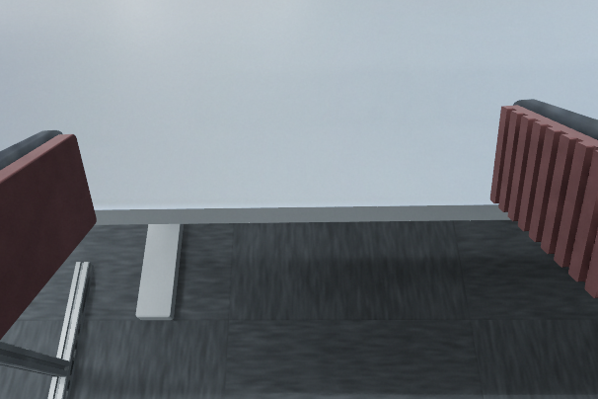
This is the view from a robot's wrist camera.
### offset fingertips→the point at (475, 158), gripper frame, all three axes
right by 131 mm, then down by 68 mm, then forward by 197 mm

